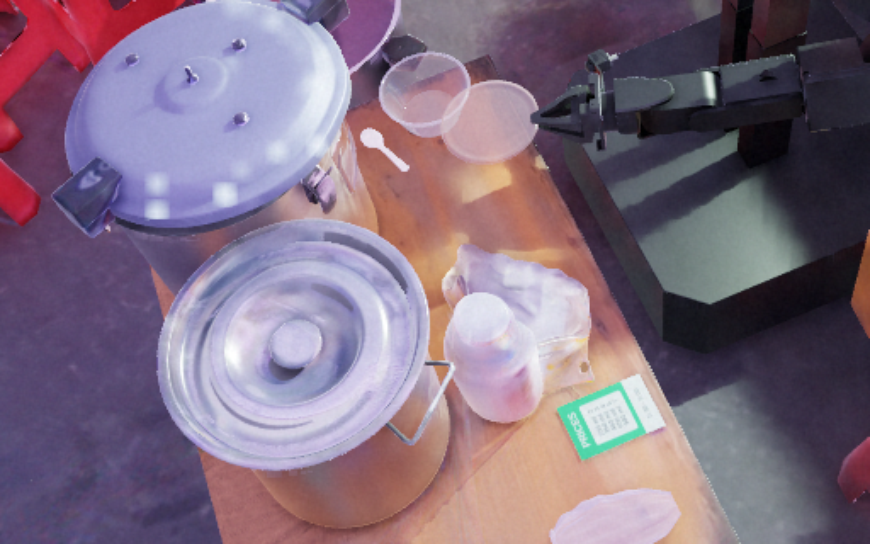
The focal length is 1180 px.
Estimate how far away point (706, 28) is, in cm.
245.1
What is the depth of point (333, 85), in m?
1.399
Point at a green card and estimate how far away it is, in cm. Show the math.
Position in the image: (631, 398)
Opposite edges: (569, 434), (652, 399)
Size in pixels = sqrt((652 - 569)**2 + (434 - 399)**2) = 90 px
True size ~ 11.9 cm
Distance from the camera = focal length * true size / size in pixels = 1180 * 11.9 / 90 = 156.0 cm
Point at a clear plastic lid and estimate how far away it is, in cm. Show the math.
Position in the image: (490, 135)
Opposite edges: (440, 122), (531, 122)
Size in pixels = 531 - 440 = 91 px
True size ~ 13.3 cm
Distance from the camera = focal length * true size / size in pixels = 1180 * 13.3 / 91 = 172.5 cm
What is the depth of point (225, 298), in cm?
140.1
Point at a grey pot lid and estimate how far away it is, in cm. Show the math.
Position in the image: (160, 109)
Opposite edges: (66, 128), (350, 97)
Size in pixels = sqrt((350 - 66)**2 + (128 - 97)**2) = 286 px
True size ~ 35.0 cm
Distance from the camera = focal length * true size / size in pixels = 1180 * 35.0 / 286 = 144.4 cm
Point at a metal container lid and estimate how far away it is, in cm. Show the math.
Position in the image: (303, 311)
Opposite edges: (166, 408), (419, 281)
Size in pixels = sqrt((419 - 166)**2 + (408 - 281)**2) = 283 px
True size ~ 31.7 cm
Distance from the camera = focal length * true size / size in pixels = 1180 * 31.7 / 283 = 132.2 cm
